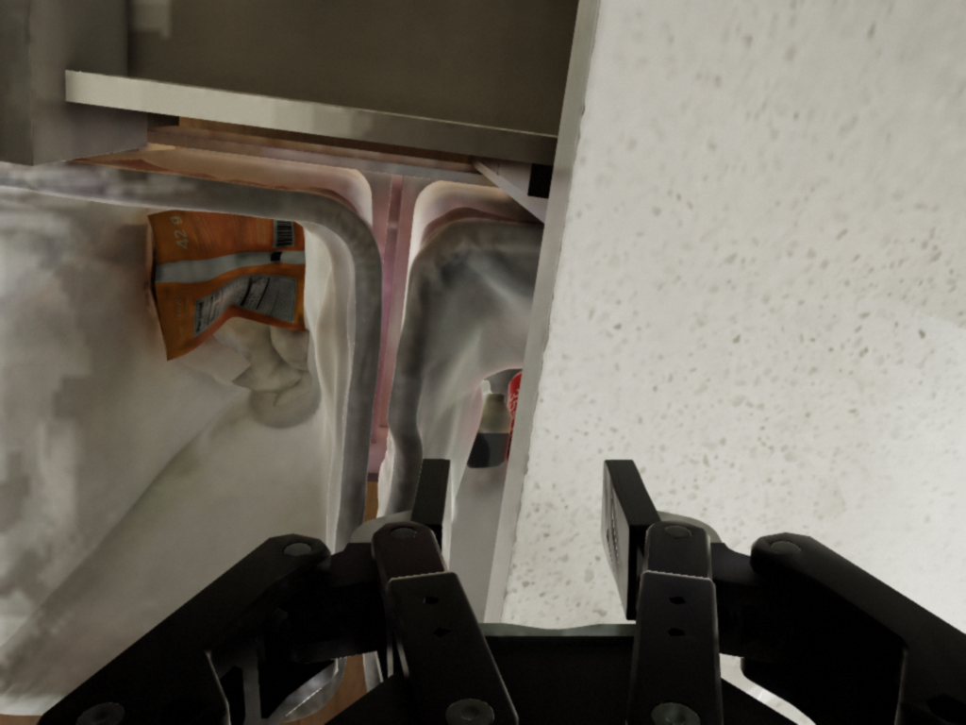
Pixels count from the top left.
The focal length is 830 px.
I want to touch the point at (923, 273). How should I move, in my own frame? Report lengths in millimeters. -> right 157 mm, up 34 mm and forward 126 mm
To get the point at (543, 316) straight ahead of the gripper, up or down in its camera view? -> up
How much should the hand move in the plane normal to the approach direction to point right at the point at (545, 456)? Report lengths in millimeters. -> right 14 mm and down 36 mm
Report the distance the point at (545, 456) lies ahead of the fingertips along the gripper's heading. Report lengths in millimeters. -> 113 mm
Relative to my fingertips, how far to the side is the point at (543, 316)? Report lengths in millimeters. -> right 13 mm
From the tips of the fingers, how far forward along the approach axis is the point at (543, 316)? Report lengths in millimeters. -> 121 mm
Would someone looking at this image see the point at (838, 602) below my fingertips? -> yes
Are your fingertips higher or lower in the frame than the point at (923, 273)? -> lower
